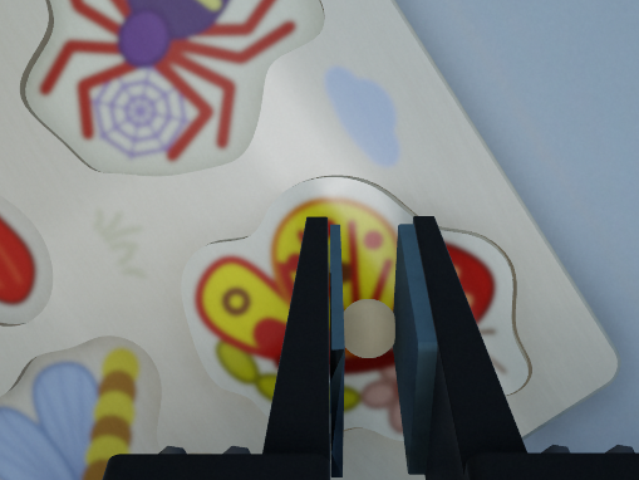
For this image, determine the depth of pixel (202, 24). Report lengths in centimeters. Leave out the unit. 17.1
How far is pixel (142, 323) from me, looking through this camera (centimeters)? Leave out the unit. 17.1
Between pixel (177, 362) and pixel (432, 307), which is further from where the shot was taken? pixel (177, 362)
